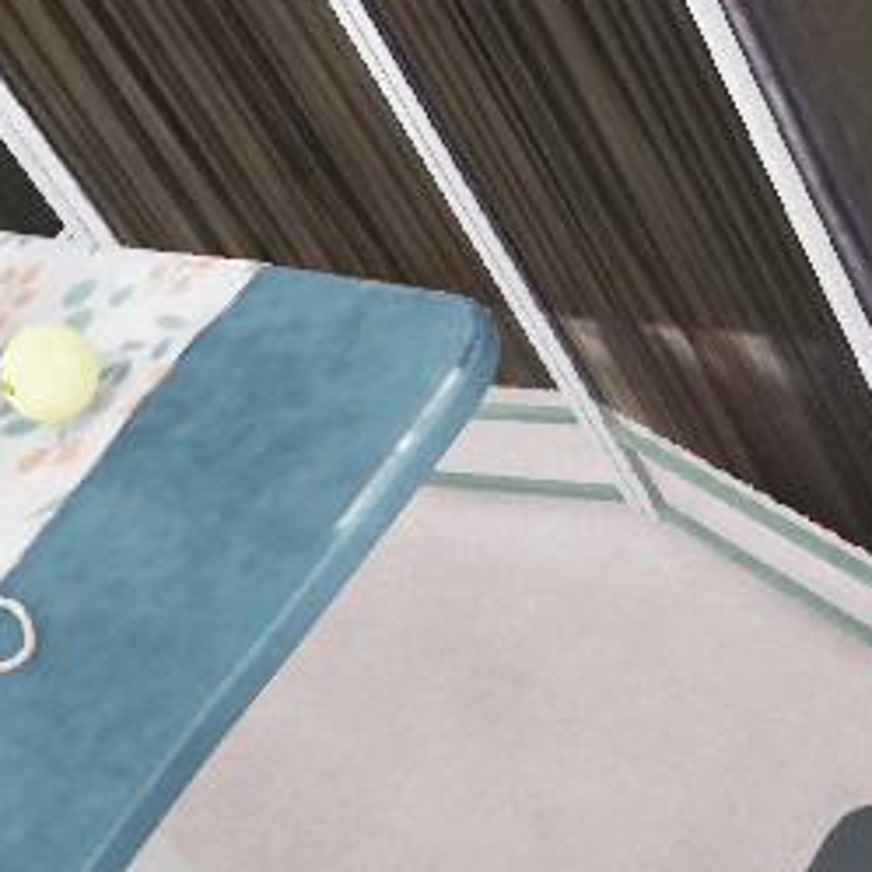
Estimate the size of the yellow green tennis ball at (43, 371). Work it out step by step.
Physical span ≈ 6.5 cm
Opposite edges: (0, 371), (98, 371)
Apparent span = 98 - 0 = 98 px
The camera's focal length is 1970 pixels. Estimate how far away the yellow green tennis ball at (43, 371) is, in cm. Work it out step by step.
Distance from the camera = focal length * physical span / apparent span = 1970 * 6.5 / 98 = 130.7 cm
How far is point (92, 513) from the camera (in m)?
1.248
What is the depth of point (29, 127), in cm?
211.8
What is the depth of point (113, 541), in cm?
121.4
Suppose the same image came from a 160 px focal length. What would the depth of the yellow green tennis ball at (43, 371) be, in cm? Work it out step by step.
Distance from the camera = focal length * physical span / apparent span = 160 * 6.5 / 98 = 10.6 cm
